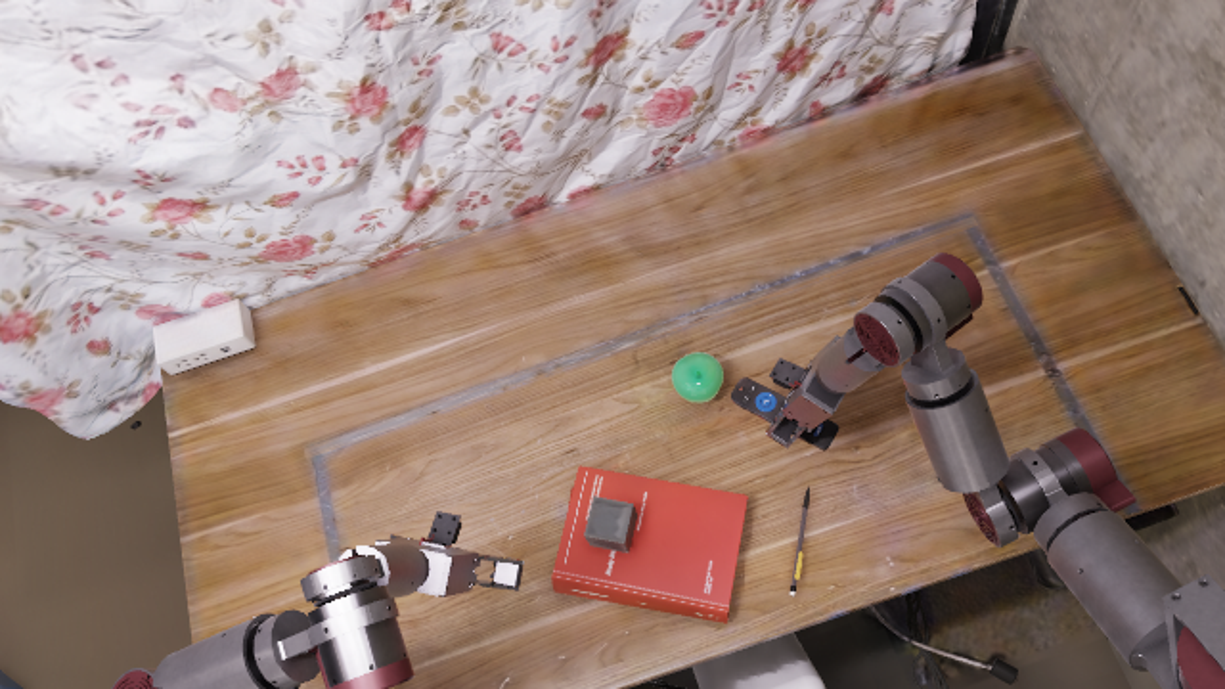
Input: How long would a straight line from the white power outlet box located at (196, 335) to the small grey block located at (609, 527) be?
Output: About 0.73 metres
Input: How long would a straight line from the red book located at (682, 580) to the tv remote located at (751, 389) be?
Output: About 0.27 metres
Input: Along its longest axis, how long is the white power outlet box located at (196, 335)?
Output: About 0.15 metres
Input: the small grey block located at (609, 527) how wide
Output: About 0.06 metres
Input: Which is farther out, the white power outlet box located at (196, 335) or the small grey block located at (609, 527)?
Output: The white power outlet box
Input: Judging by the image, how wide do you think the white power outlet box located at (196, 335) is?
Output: About 0.08 metres
